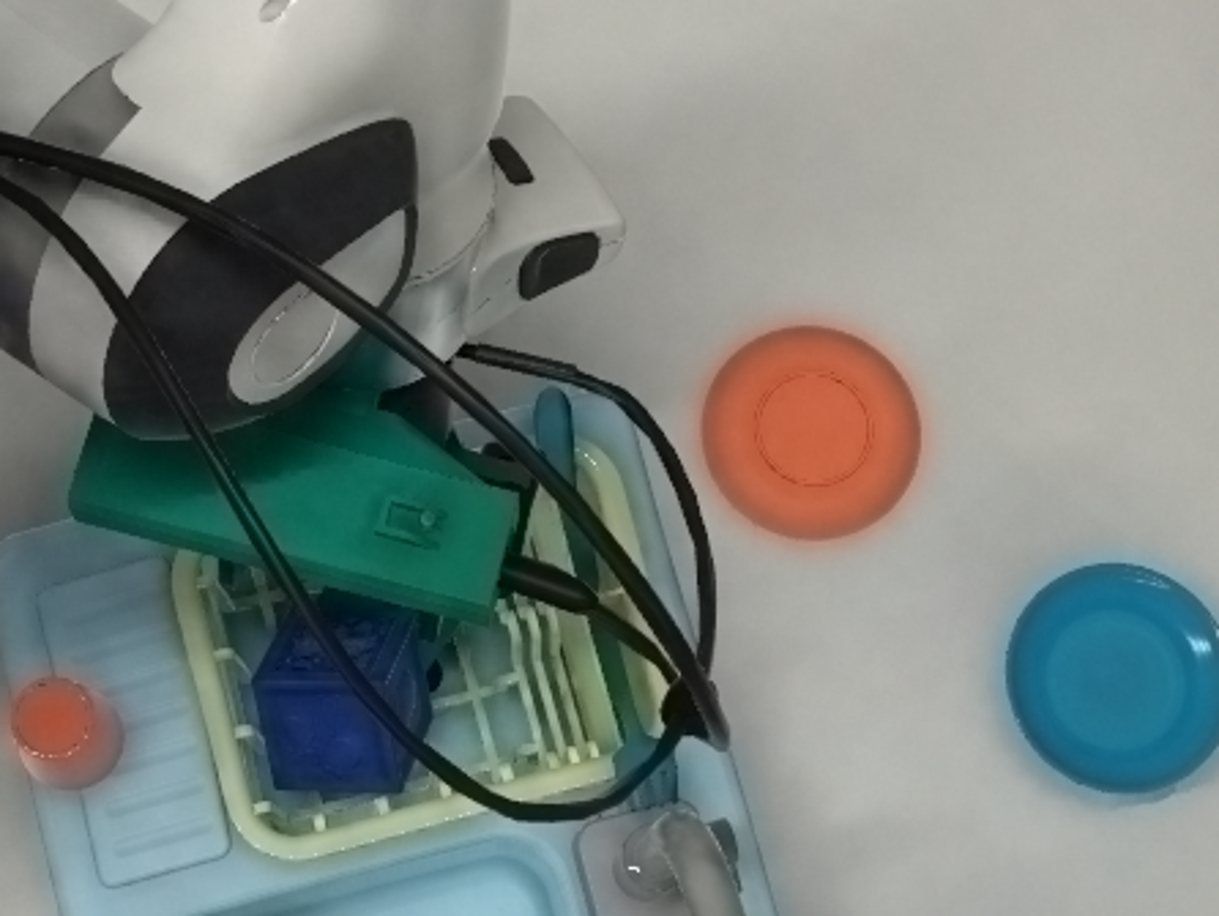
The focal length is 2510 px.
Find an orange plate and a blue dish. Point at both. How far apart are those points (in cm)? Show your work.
Orange plate: at (804, 463), depth ≈ 109.9 cm
Blue dish: at (1094, 649), depth ≈ 105.4 cm
Difference across the image ≈ 14.3 cm
Depth difference = 109.9 - 105.4 = 4.5 cm
Distance = √(difference across the image² + depth difference²) = √(14.3² + 4.5²) = 15.0 cm
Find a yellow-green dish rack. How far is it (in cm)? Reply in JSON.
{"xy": [348, 832], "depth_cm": 96.4}
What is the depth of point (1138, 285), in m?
1.131
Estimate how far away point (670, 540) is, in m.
1.099
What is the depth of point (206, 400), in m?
0.647
